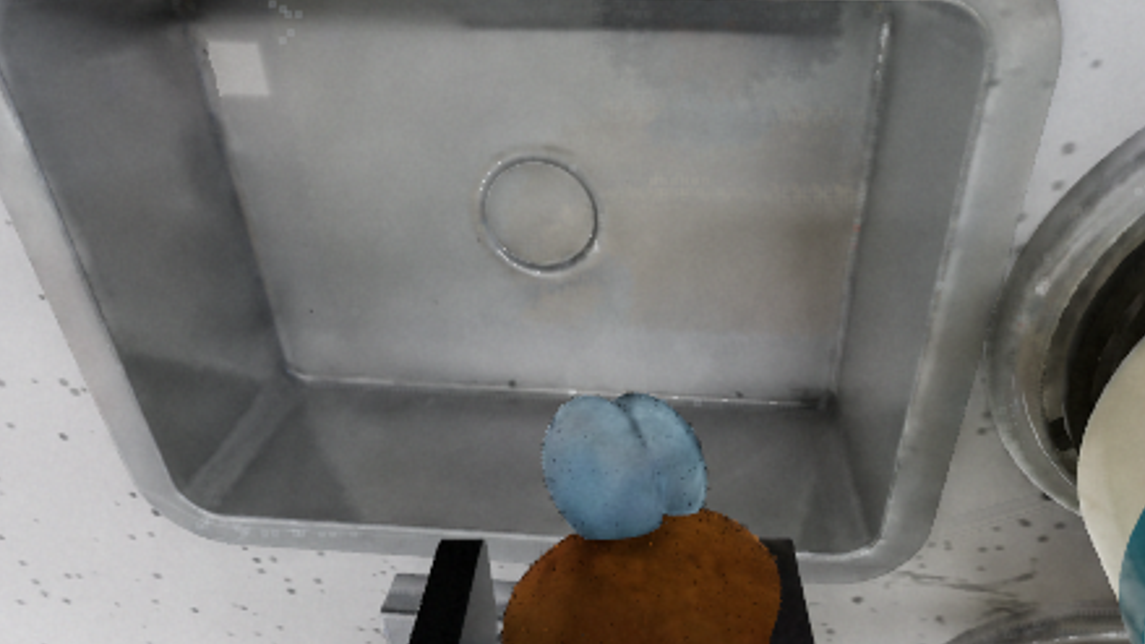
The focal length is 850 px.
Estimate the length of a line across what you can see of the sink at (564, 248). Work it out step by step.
Actual span: about 25.5 cm
Edges: (21, 242), (1009, 254)
Span in the image = sqrt((1009 - 21)^2 + (254 - 242)^2) = 988 px
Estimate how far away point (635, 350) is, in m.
0.309
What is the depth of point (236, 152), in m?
0.277
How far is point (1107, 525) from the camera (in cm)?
19.0
